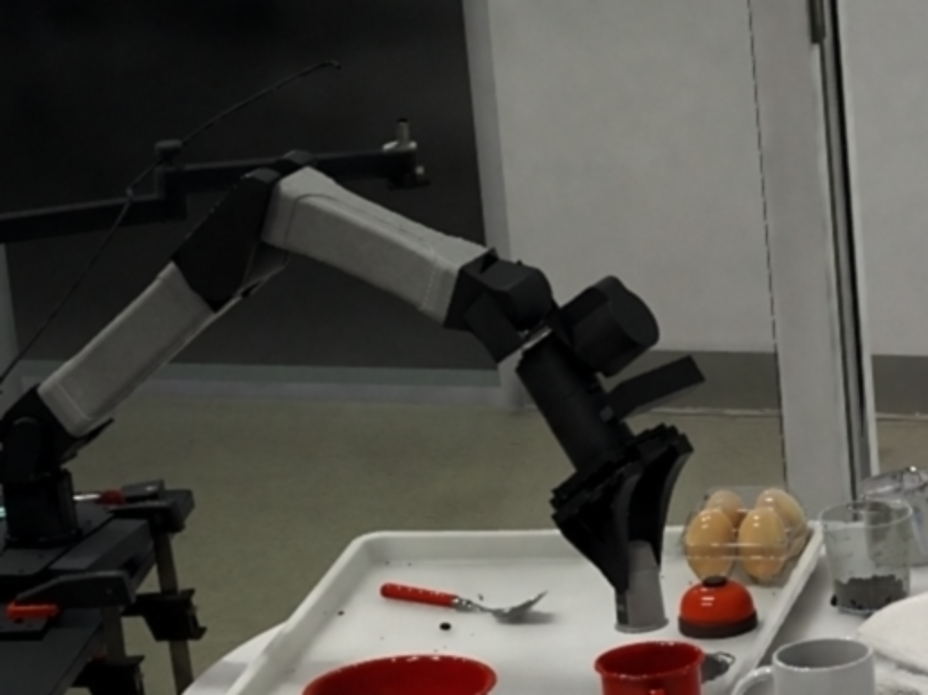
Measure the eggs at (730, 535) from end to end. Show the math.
Actual span ~ 11.9 cm
Opposite edges: (681, 535), (806, 535)
Apparent span = 806 - 681 = 125 px
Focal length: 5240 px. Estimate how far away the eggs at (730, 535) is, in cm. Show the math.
Depth = focal length * actual span / apparent span = 5240 * 11.9 / 125 = 498.8 cm
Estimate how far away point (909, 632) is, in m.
4.328
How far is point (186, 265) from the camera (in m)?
4.413
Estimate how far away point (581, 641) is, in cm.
459.6
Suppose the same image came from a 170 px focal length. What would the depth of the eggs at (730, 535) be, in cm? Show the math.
Depth = focal length * actual span / apparent span = 170 * 11.9 / 125 = 16.2 cm
